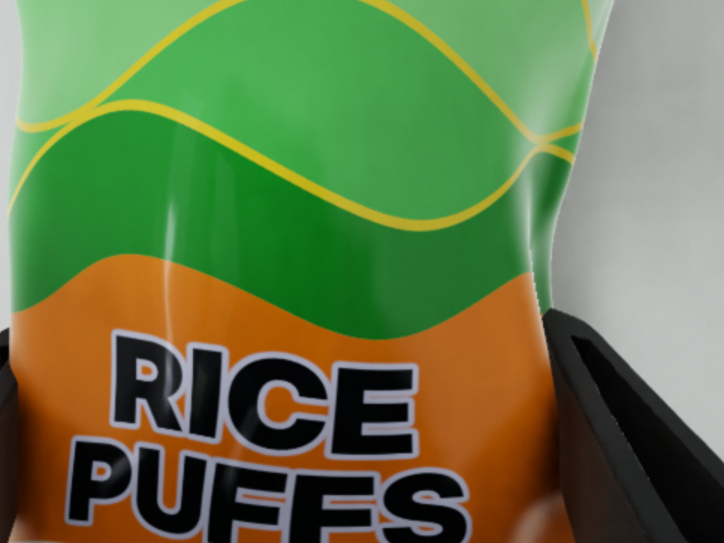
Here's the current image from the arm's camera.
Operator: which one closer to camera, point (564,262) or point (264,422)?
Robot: point (264,422)
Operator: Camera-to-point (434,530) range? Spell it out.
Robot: ninety-five millimetres
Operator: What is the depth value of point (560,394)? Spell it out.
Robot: one hundred twelve millimetres
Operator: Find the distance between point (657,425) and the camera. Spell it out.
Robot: one hundred one millimetres
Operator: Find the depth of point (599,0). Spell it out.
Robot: one hundred thirteen millimetres
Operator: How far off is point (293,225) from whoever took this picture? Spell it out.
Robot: eighty-nine millimetres
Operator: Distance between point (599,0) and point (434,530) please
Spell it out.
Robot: seventy-three millimetres
